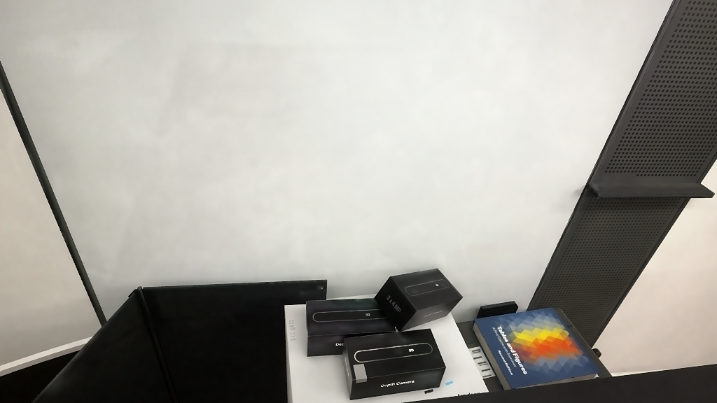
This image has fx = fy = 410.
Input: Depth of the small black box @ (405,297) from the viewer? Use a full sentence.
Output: The small black box @ (405,297) sits 91.8 cm from the camera.
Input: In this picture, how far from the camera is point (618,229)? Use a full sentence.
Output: Point (618,229) sits 110.3 cm from the camera.
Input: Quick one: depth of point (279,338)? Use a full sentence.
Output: In this image, the depth of point (279,338) is roughly 113.5 cm.
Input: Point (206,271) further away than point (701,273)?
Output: No.
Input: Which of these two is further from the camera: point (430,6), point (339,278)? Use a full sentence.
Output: Given point (430,6) and point (339,278), the farther one from the lens is point (339,278).
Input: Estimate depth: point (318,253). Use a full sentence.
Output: Measured from the camera, point (318,253) is 102.3 cm away.
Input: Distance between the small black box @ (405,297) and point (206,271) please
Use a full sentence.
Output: A straight line from the small black box @ (405,297) to point (206,271) would be 48.8 cm long.
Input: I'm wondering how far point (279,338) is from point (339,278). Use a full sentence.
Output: Measured point to point, point (339,278) and point (279,338) are 24.7 cm apart.
